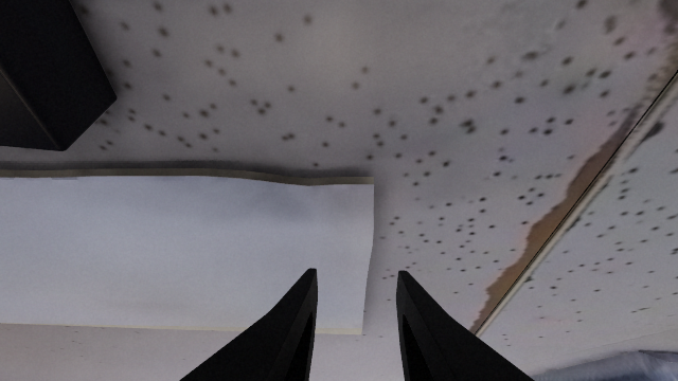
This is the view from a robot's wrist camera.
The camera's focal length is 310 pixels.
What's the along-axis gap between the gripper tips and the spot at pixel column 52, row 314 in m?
0.066 meters forward.
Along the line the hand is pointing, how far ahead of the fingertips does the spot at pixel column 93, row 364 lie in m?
Approximately 0.134 meters.
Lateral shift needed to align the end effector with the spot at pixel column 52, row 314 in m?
For the spot at pixel column 52, row 314: 0.223 meters to the left.
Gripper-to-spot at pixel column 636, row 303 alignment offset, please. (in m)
0.169 meters to the right and 0.062 meters down, then it's aligned.
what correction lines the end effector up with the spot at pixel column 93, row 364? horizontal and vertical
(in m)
Roughly 0.307 meters to the left and 0.271 meters down.
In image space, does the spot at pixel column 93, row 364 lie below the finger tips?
Yes.
